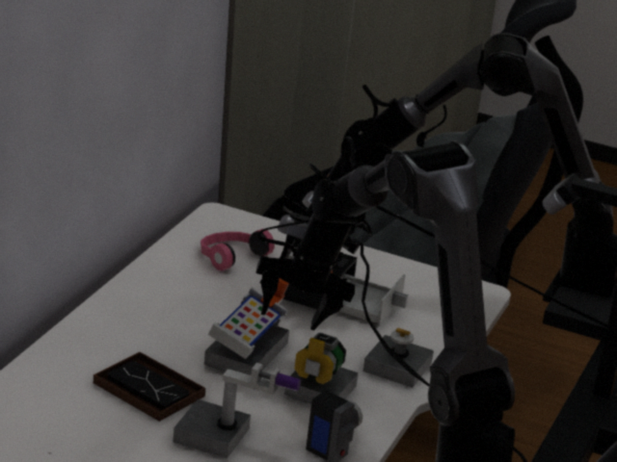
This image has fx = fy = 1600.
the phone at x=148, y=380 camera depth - 2.37 metres
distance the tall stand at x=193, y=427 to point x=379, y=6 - 2.00 metres
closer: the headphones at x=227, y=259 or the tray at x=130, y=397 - The tray
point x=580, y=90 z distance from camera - 3.25 metres
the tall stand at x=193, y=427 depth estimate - 2.25 metres
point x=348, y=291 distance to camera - 2.31 metres
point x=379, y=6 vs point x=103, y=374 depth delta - 1.65 metres
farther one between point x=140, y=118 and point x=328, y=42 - Point x=328, y=42
